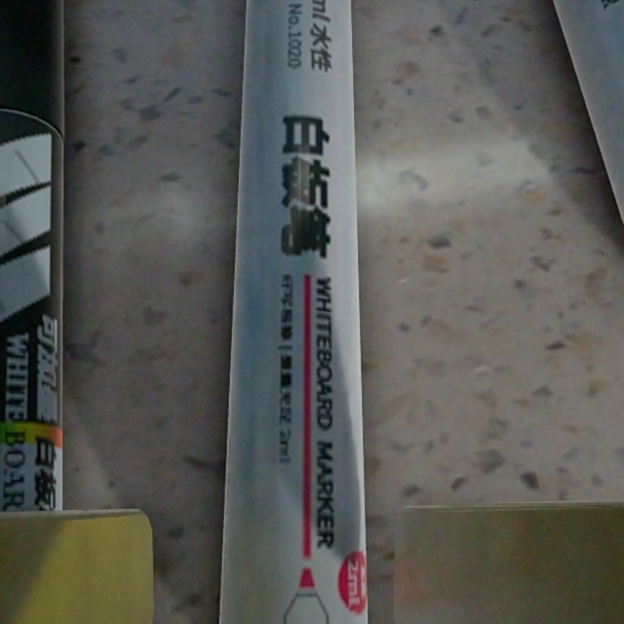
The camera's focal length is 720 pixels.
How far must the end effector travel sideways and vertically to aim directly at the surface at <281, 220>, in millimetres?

right by 1 mm and up by 38 mm

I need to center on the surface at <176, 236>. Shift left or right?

left

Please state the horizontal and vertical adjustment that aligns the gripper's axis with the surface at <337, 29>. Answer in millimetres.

right by 8 mm and up by 64 mm

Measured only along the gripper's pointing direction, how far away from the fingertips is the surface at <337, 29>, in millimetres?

29 mm

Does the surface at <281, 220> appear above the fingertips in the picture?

yes

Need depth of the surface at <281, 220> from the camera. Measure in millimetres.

88 mm

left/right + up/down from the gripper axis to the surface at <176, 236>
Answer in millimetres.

left by 15 mm and up by 36 mm

